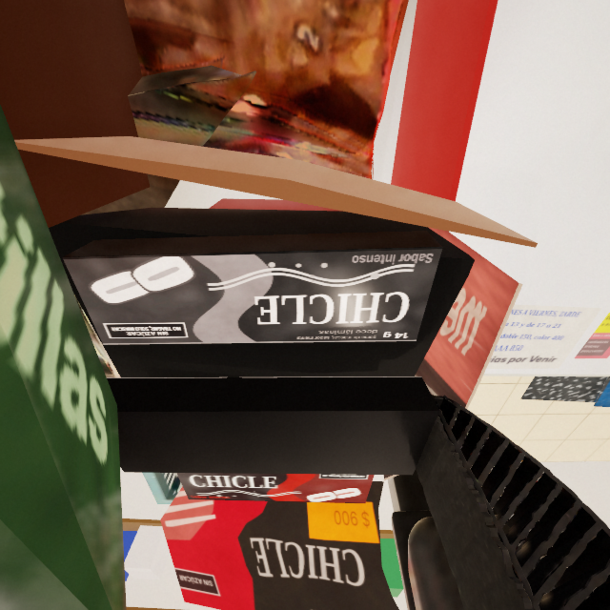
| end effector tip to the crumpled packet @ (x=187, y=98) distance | 10.1 cm |
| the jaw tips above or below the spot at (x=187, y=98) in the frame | below |
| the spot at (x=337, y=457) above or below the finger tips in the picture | below |
